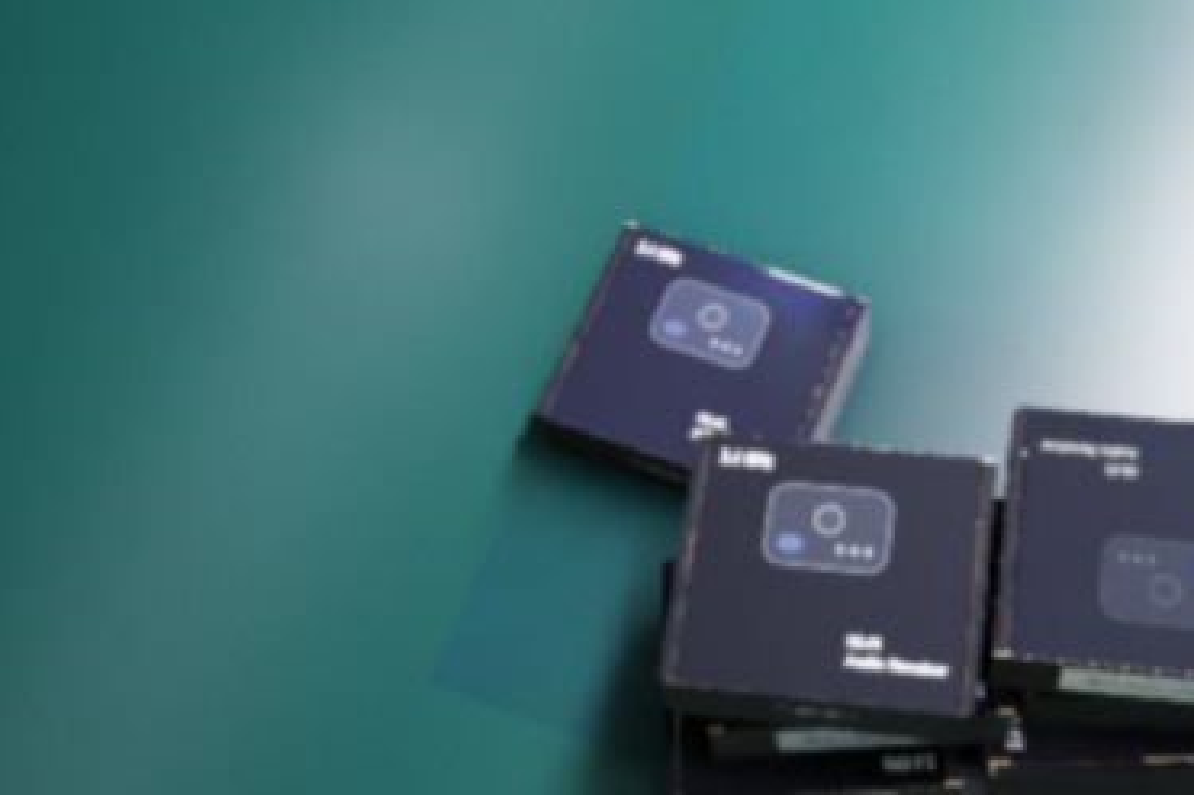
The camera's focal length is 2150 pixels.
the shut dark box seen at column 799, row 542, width 4.2 inches.
